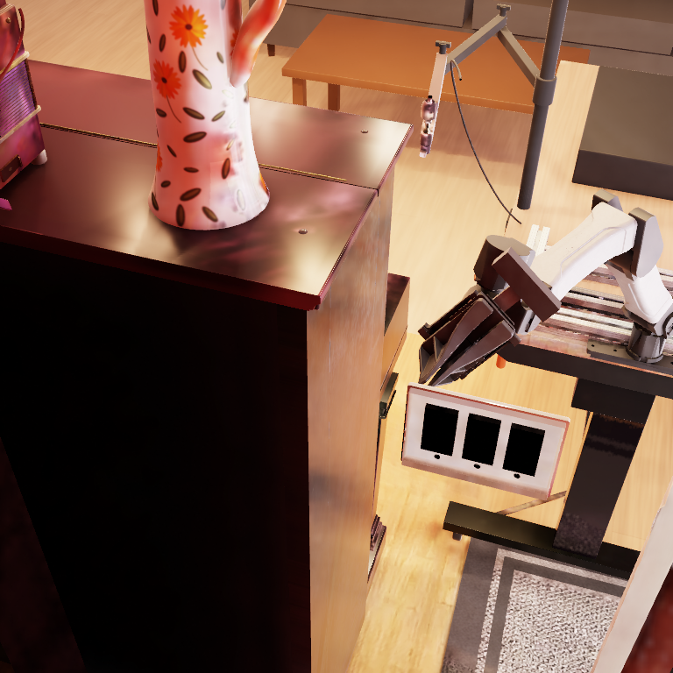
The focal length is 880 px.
Tell me the distance between the piano top lid near 284,124 and the floral vase near 215,131. (in m)
0.27 metres or so.
distance from camera to the switch plate near 463,428? (in m)
It's roughly 0.96 metres from the lens.
Looking at this photo, is the point at 370,592 or the piano top lid near 284,124 farther from where the picture was taken?
The point at 370,592 is further away.
Which one is closer up, the floral vase near 215,131 or the point at 218,618?
The floral vase near 215,131, I think.
The point at 183,226 is how far from the camera? (in m)
Somewhere near 1.02 metres.
Are the camera and the point at 194,456 separated by more than 0.5 metres?
yes
